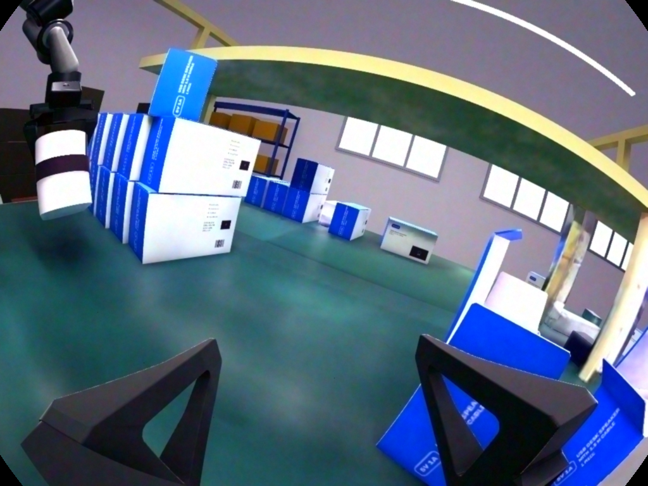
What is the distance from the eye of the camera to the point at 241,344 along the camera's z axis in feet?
0.842

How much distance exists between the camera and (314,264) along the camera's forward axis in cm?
56.0

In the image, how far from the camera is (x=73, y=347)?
15.0 centimetres

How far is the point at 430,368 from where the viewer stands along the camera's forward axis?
95mm

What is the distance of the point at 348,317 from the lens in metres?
0.381

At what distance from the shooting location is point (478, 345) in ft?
0.416

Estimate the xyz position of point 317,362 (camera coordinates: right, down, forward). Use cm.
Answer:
(-0.7, 12.8, 26.7)

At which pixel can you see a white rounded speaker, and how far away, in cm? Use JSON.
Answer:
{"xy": [52, 180], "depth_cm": 18.4}

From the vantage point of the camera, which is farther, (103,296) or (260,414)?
(103,296)

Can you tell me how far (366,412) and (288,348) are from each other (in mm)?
109

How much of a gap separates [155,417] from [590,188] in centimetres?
74.2

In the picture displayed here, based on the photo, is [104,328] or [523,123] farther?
[523,123]

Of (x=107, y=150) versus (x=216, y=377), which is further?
(x=107, y=150)

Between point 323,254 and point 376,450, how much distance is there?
0.506 metres

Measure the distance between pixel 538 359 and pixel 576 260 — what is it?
71.7 centimetres

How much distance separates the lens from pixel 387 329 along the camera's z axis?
1.240 feet

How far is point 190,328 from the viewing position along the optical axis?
0.249 meters

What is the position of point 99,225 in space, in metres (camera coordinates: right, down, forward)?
(-0.432, -0.034, 0.386)
